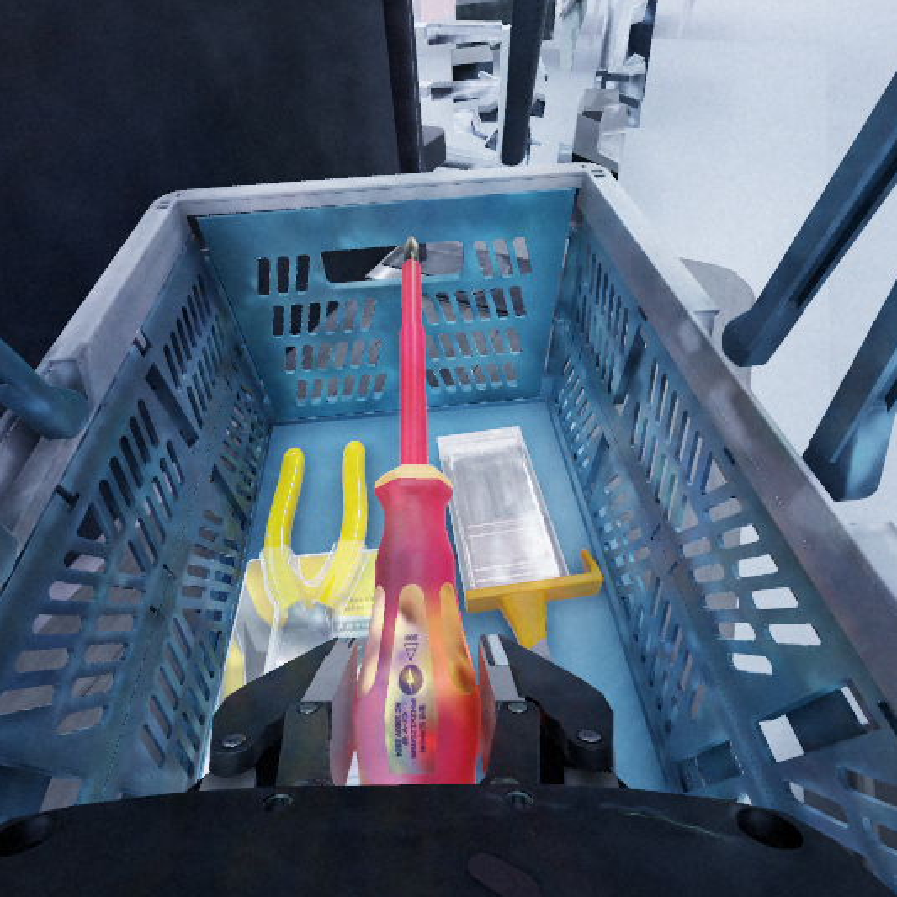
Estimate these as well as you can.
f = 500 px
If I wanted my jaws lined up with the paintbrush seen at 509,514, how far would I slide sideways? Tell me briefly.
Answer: Something like 4.4 centimeters right.
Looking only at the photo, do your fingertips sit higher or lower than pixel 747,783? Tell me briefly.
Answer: The fingertips are higher in the photo.
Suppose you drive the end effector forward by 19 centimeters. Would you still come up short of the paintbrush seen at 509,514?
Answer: No
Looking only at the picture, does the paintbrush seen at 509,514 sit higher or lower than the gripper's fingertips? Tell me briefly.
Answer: The paintbrush seen at 509,514 is higher in the picture.
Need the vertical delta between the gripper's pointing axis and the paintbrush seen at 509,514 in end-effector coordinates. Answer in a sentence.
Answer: Nudge it 3.6 centimeters up.
